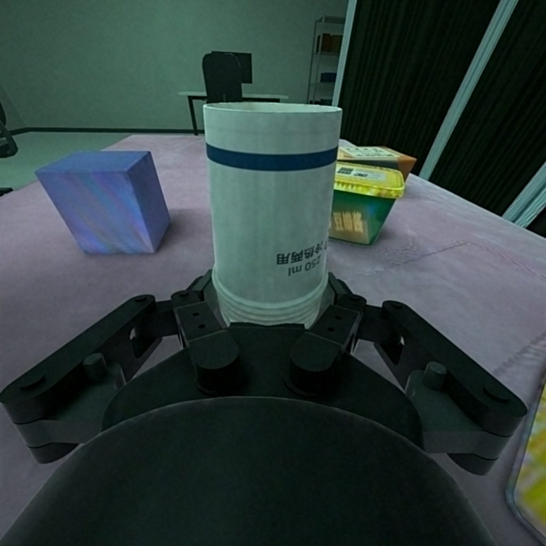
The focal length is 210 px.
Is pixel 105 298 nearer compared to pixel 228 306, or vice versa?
pixel 228 306

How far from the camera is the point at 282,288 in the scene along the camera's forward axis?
0.105 meters

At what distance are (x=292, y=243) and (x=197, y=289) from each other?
0.060 m

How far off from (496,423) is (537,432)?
101 mm

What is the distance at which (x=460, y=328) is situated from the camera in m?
0.157

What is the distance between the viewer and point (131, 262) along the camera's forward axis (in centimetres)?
20.3

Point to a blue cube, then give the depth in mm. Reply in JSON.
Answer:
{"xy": [111, 207], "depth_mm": 183}

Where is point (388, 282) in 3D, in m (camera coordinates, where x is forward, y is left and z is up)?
(0.192, -0.104, -0.009)

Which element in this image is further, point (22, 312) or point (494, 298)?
point (494, 298)

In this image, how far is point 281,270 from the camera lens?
0.098m

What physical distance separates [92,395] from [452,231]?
35.8 centimetres

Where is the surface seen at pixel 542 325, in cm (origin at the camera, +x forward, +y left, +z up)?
(16.1, -20.3, -4.0)

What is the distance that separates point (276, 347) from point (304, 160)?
6.6 cm

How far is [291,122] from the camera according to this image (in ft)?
0.217

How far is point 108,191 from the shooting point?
0.176 metres

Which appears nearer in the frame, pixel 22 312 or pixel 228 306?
pixel 228 306

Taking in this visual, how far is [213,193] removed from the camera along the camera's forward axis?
9.1 cm

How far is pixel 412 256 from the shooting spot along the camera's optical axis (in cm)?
22.5

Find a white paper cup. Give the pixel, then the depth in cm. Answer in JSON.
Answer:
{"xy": [290, 213], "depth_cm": 8.3}
